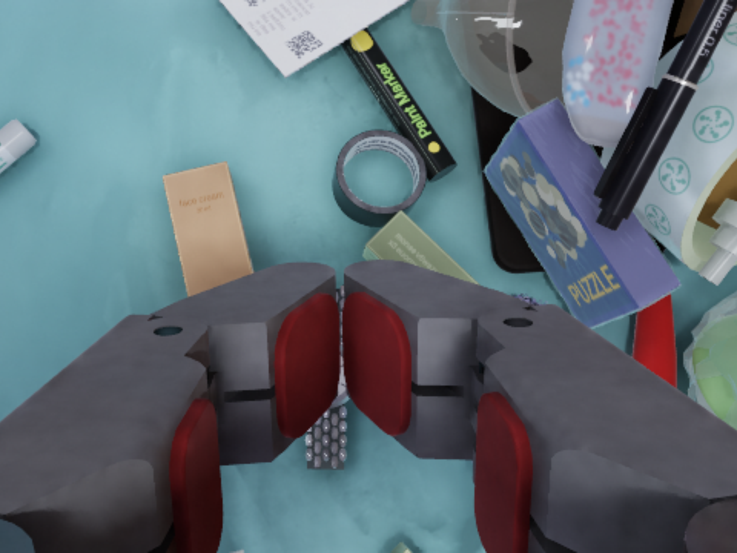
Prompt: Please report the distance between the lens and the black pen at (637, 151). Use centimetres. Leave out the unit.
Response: 26.3

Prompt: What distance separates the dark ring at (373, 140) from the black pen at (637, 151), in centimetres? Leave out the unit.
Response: 11.8

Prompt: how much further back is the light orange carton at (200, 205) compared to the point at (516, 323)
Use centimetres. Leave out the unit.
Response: 15.8

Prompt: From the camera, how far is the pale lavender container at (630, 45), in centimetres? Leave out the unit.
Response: 26.2

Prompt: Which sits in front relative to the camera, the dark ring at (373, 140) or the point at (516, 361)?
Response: point at (516, 361)

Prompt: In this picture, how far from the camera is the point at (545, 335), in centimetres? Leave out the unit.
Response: 15.5

